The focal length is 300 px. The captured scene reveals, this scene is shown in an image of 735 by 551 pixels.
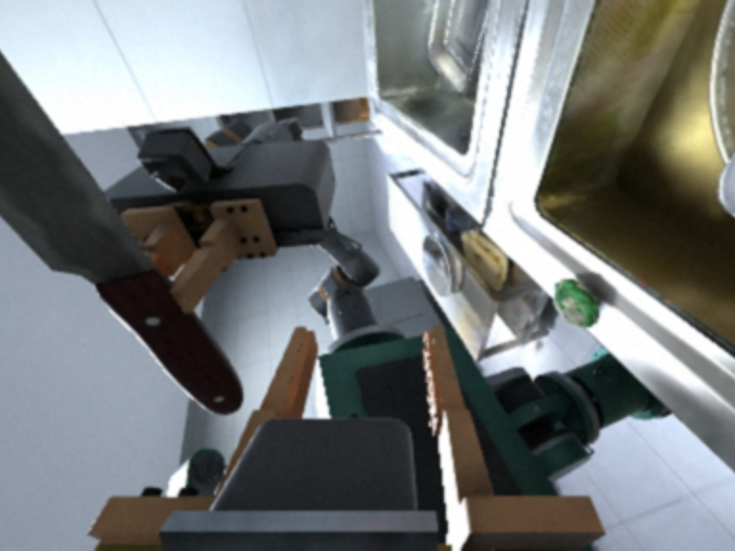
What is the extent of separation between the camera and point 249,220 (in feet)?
0.613

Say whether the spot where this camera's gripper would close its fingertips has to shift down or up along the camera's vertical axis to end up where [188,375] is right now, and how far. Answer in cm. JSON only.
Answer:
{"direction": "down", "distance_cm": 2.9}

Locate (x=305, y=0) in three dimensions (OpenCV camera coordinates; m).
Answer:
(-0.195, -0.915, 1.033)

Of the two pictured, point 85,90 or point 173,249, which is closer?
point 173,249

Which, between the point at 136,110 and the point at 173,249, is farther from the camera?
the point at 136,110

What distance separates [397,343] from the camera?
49.8 centimetres

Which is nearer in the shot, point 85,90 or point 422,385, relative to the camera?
point 422,385

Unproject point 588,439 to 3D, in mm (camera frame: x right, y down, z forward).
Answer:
(350, 256, 444)

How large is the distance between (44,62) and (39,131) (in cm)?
136.5

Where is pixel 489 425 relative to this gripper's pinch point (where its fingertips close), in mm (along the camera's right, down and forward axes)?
(168, 180, 279)

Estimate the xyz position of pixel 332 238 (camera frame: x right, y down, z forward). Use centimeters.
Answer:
(-6.7, -7.9, 65.3)

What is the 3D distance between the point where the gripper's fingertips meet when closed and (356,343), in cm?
40.8

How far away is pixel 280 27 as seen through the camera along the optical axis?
3.484 feet

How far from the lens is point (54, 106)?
3.487 ft

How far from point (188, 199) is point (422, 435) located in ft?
1.182

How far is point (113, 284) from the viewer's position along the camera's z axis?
13.4 centimetres

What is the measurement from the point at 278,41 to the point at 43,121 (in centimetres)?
126.1

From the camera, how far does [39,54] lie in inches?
38.67

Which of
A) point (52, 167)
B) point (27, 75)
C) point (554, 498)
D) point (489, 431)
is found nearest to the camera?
point (554, 498)

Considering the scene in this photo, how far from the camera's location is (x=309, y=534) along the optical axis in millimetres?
30

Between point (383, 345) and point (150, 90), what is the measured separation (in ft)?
3.962

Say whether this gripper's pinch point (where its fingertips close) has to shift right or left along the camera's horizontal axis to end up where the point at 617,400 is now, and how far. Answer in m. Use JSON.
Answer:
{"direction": "right", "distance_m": 0.413}

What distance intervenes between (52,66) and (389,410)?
4.582 feet

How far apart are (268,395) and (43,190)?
0.334 ft

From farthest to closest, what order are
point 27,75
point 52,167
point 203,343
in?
point 27,75 > point 203,343 > point 52,167

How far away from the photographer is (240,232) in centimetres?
19.2

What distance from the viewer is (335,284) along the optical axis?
26.45 inches
